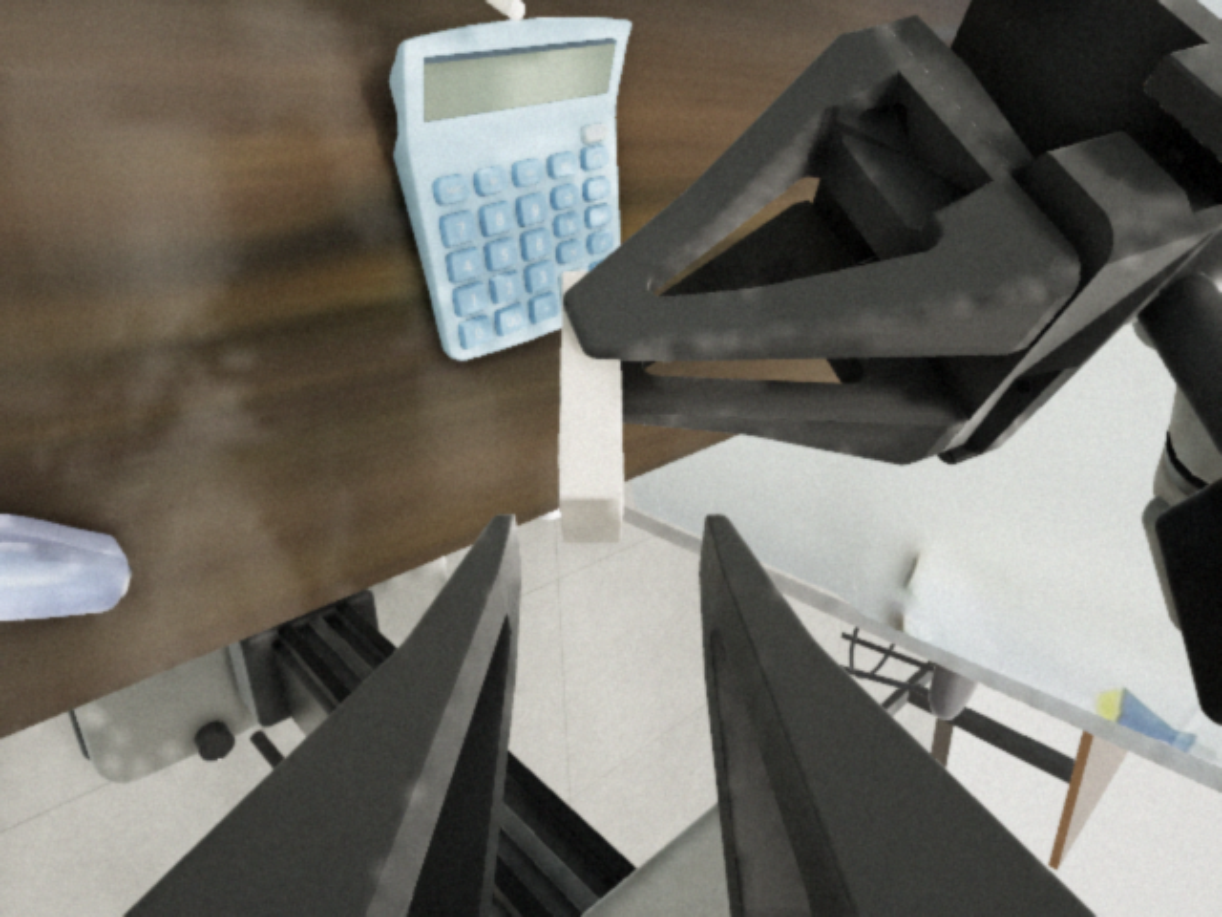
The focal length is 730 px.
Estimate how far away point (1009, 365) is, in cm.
13.6
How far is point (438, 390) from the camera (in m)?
0.385
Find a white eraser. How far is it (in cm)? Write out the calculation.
Pixel: (602, 407)
Endpoints: (559, 420), (621, 420)
Size in the image = 621 − 559 = 62 px
Physical size ≈ 1.1 cm
Distance from the camera = focal length × physical size / size in the image = 730 × 1.1 / 62 = 13.0 cm
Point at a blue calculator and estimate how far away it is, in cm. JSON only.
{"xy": [489, 201], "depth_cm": 35.9}
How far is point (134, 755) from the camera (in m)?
0.853
